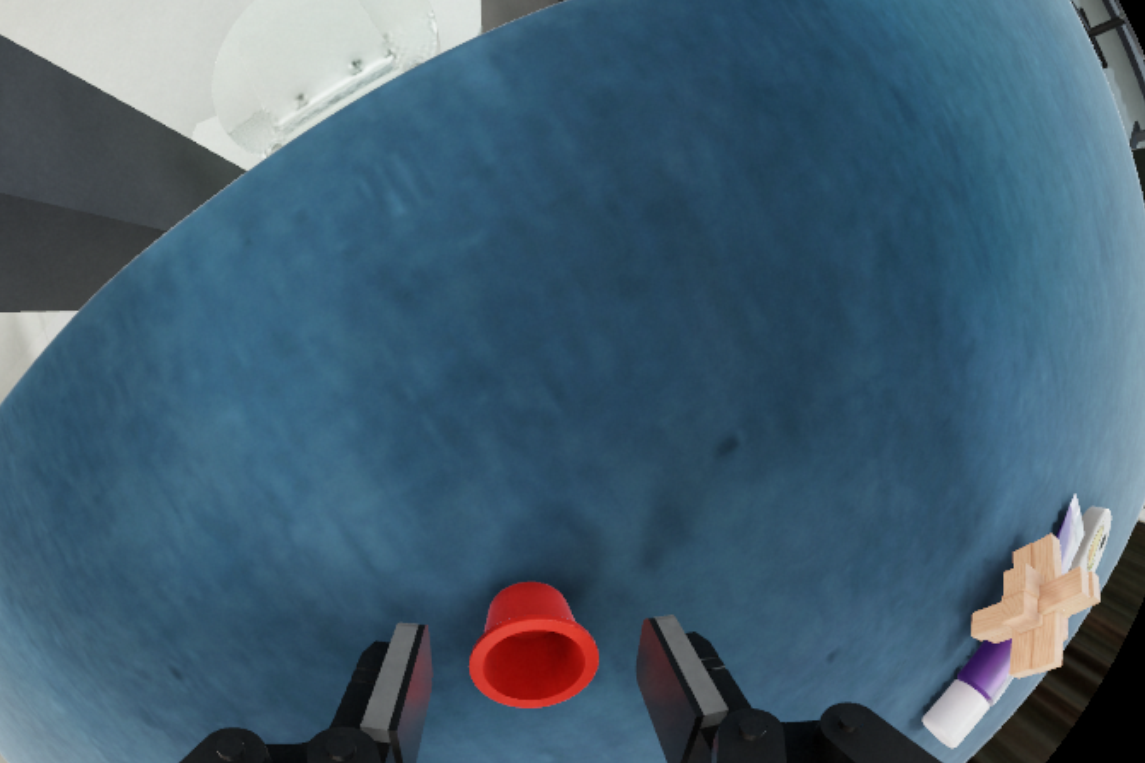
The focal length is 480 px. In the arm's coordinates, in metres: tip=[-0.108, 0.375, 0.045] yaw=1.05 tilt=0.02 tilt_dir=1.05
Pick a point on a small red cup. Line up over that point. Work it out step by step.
Small red cup: at (562, 658)
Spot straight below the gripper: (529, 603)
Offset right in the picture ≈ 0.009 m
Offset up in the picture ≈ -0.011 m
Picture right, in the arm's axes = (cos(yaw), sin(yaw)) = (cos(1.05), sin(1.05)) = (0.498, 0.867)
Picture up, in the arm's axes = (-sin(yaw), cos(yaw)) = (-0.867, 0.498)
Move = offset right * picture right + offset up * picture up = 0.009 * (0.498, 0.867) + (-0.011) * (-0.867, 0.498) = (0.014, 0.002) m
Target = tip + move = (-0.108, 0.375) + (0.014, 0.002) = (-0.094, 0.377) m
Length of the move = sqrt(0.014^2 + 0.002^2) = 0.014 m
Already lined up (within 0.02 m)? 0.014 < 0.02, so yes
